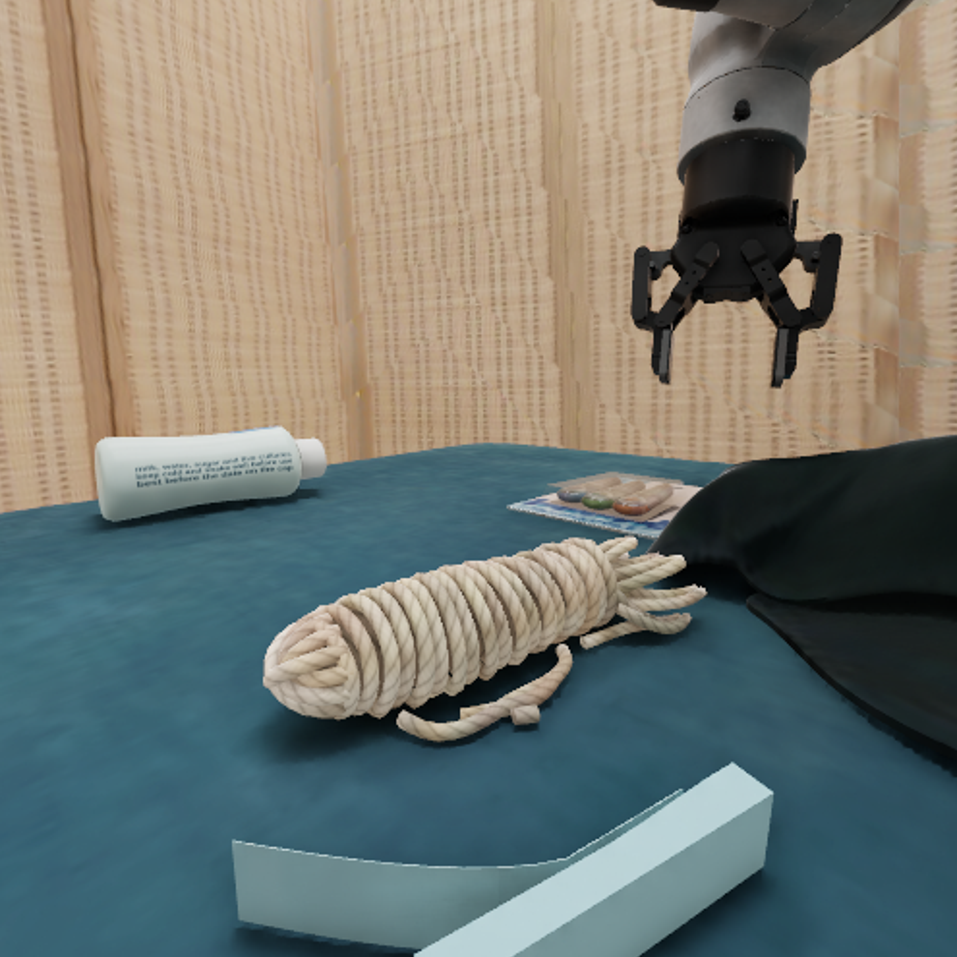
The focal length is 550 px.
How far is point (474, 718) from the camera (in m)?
0.162
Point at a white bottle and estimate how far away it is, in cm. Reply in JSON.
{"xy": [147, 478], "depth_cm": 41.0}
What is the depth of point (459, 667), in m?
0.171
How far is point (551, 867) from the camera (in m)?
0.099
